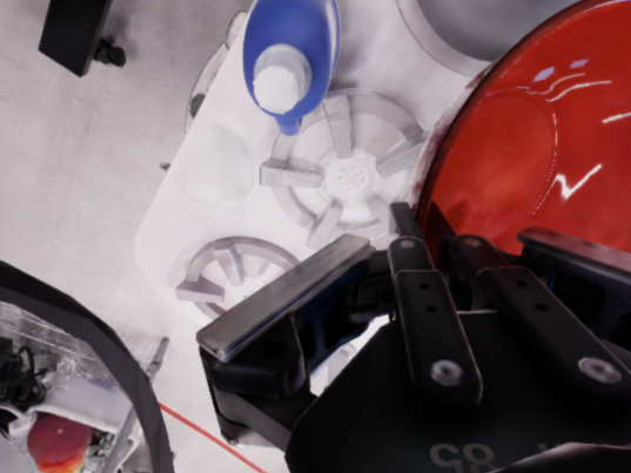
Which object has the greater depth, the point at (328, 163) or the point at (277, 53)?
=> The point at (328, 163).
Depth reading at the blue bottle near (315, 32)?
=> 177 mm.
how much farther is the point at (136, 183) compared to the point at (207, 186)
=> 518 mm.
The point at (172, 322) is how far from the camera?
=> 1151 mm.
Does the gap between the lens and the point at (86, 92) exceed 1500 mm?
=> No.
